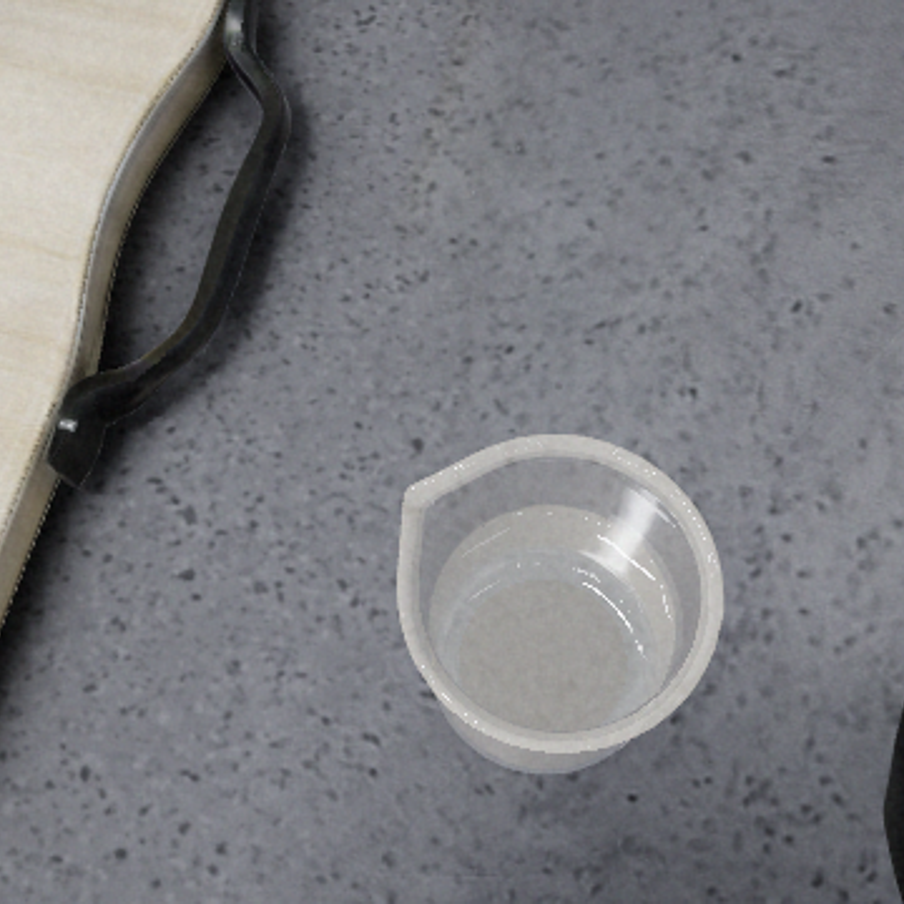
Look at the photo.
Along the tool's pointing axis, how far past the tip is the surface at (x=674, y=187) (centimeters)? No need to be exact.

19cm.

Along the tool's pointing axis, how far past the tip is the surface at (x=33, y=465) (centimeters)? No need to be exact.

13cm.

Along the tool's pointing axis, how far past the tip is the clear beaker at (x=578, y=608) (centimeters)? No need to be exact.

10cm.

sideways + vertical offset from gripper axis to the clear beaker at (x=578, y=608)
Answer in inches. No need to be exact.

The alignment correction needed for the clear beaker at (x=578, y=608) in the tool frame is 1in right and 2in down.

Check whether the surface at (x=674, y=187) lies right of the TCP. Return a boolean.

true

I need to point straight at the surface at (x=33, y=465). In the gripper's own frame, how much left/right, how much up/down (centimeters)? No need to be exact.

In the tool frame, pointing the fingers straight at the surface at (x=33, y=465) calls for a shift of 8cm left and 4cm down.

